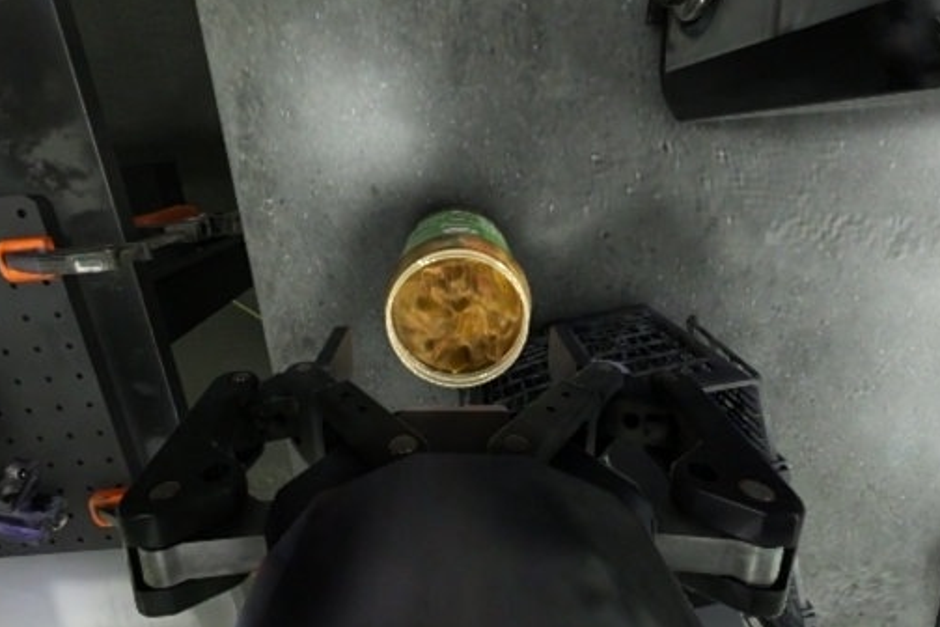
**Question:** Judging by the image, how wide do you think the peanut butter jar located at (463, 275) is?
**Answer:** 2.8 inches.

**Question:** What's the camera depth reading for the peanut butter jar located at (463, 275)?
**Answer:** 8.4 inches.

